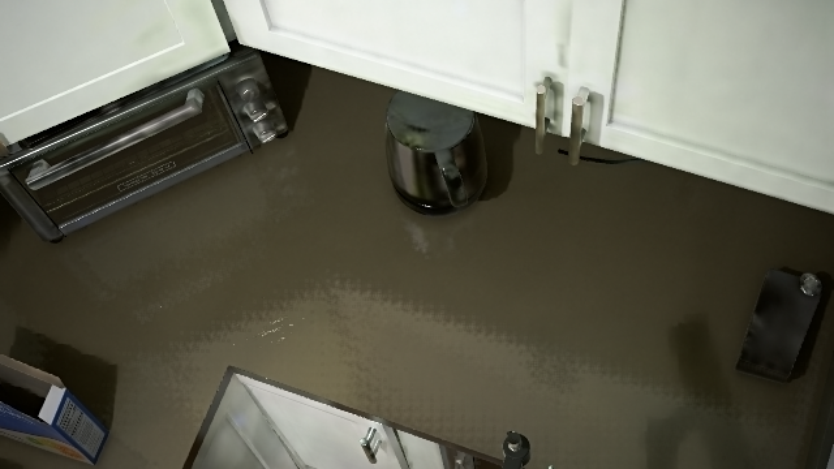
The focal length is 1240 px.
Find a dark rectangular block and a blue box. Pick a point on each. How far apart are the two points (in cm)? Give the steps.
Dark rectangular block: pixel (769, 344), depth ≈ 188.6 cm
Blue box: pixel (65, 427), depth ≈ 179.8 cm
Difference across the image ≈ 105.2 cm
Depth difference = 188.6 − 179.8 = 8.8 cm
Straight-line distance = √(difference across the image² + depth difference²) = √(105.2² + 8.8²) = 105.6 cm
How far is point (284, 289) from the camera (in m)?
2.044
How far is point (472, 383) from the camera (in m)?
1.954
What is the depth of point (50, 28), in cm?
152.6
